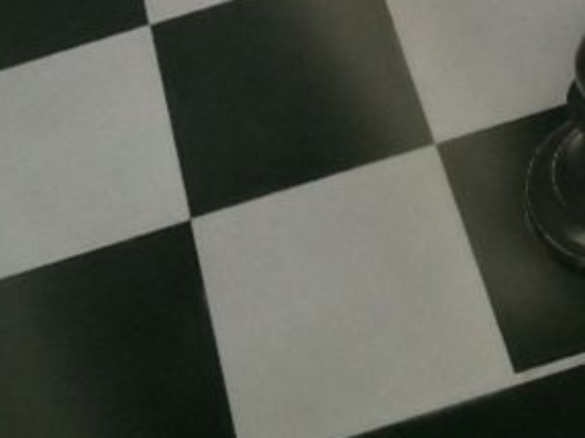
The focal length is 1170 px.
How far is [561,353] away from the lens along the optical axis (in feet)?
0.42

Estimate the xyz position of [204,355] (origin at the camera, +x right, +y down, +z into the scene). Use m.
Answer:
(-0.010, 0.016, 0.138)

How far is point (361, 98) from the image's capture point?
14.9 cm

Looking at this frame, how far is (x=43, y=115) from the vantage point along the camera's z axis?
0.522 feet

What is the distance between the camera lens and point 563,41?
147 mm

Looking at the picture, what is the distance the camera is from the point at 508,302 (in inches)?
5.21

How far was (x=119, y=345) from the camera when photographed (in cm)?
14.1

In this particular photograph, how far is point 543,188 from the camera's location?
131 mm

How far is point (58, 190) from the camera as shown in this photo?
0.15 meters

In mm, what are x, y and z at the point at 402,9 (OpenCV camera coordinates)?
(15, -28, 155)

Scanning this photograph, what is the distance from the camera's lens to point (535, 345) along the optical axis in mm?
129
